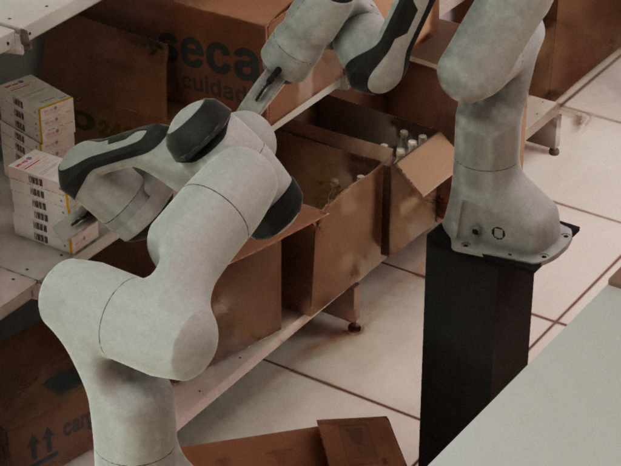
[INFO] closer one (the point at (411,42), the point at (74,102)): the point at (411,42)
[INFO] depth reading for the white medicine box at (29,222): 3.2 metres
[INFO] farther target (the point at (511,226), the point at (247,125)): the point at (511,226)
